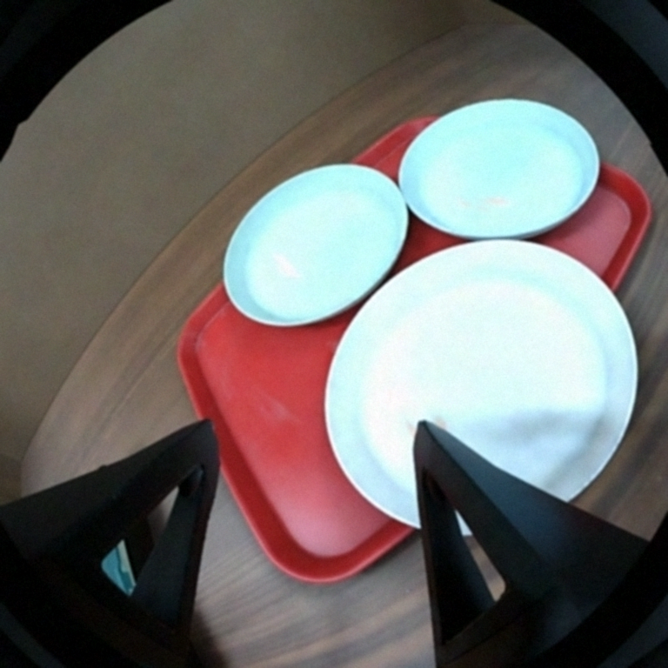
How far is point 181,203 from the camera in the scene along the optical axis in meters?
0.510

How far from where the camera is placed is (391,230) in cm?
28.3

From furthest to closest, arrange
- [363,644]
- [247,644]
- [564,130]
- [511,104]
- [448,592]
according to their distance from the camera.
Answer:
[511,104] > [564,130] > [247,644] > [363,644] > [448,592]

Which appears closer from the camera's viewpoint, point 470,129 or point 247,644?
point 247,644

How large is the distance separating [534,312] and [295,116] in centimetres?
55.8

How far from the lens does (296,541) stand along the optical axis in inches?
7.70

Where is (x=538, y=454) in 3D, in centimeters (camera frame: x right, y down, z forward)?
(10.2, 6.0, 13.7)

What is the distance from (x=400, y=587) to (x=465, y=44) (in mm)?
845

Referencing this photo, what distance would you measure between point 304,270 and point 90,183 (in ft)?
1.371

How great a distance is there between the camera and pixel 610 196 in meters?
0.200

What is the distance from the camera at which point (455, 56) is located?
45.3 centimetres

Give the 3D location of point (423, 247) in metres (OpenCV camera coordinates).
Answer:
(0.074, -0.072, 0.265)

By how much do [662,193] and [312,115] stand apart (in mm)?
574

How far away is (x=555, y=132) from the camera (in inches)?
8.96

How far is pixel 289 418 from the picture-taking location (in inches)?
9.69

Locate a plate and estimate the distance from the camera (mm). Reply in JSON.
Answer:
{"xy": [442, 180], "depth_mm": 282}

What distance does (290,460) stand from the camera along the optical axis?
22.8cm

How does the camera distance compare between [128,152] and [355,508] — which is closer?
[355,508]
